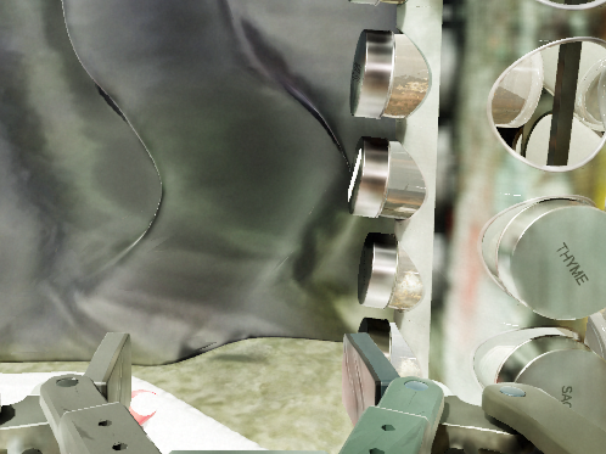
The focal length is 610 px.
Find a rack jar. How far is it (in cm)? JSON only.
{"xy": [387, 287], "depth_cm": 33.9}
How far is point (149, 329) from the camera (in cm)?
50.6
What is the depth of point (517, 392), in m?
0.126
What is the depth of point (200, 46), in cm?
55.1
